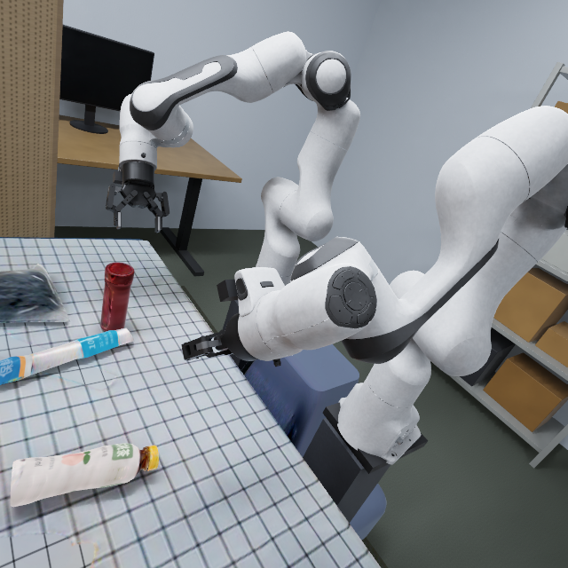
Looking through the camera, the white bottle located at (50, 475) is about 58.7 cm away.
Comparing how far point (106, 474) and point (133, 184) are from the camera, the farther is point (133, 184).
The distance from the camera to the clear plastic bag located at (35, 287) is 96.2 cm.
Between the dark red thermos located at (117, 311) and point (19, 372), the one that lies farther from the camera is the dark red thermos located at (117, 311).
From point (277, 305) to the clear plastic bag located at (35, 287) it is 77.9 cm.
